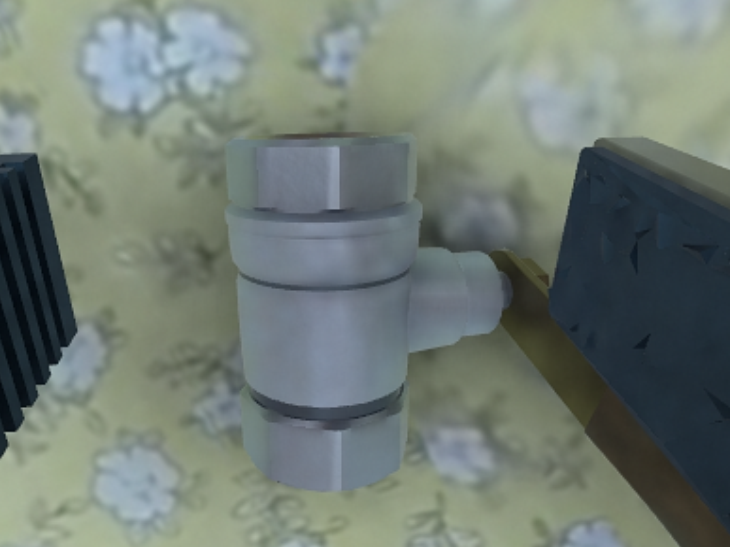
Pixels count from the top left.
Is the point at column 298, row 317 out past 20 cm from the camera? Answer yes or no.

No

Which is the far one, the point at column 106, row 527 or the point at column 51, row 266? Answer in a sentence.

Of the point at column 106, row 527 and the point at column 51, row 266, the one with the larger depth is the point at column 106, row 527.

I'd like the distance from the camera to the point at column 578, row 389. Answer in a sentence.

The camera sees the point at column 578, row 389 at a depth of 11.7 cm.

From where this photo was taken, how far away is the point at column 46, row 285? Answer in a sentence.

The camera sees the point at column 46, row 285 at a depth of 6.6 cm.

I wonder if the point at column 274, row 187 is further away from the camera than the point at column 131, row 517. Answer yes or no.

No

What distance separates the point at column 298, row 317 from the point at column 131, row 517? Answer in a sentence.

As the crow flies, the point at column 298, row 317 to the point at column 131, row 517 is 9.3 cm.

